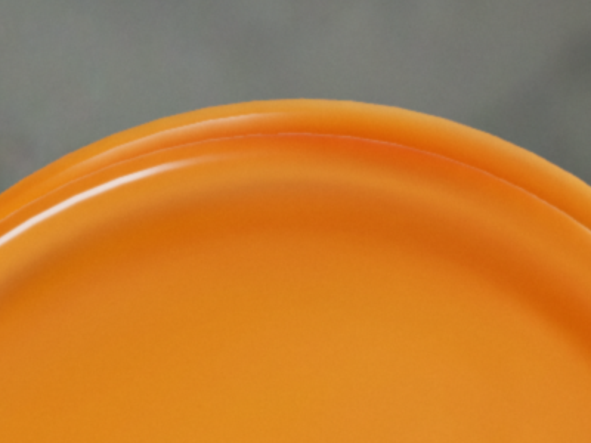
- What's the depth to the spot at (574,328) in centimetres? Tell me briefly.
- Somewhere near 8.3 cm.
- what's the real distance the spot at (584,362) to the spot at (571,241)
Report lengths in centimetres. Tell me briefly.
- Around 0.9 cm.
- Distance of the spot at (328,397) from camera < 4 cm? Answer yes or no.
- no
- Can you measure the spot at (574,328) to the spot at (526,338) in centimetres? Tell me briefly.
- Somewhere around 0.4 cm.
- How far are the spot at (160,340) and the spot at (87,306) from each other in centimetres? Tell me briefly.
- Around 0.6 cm, point to point.
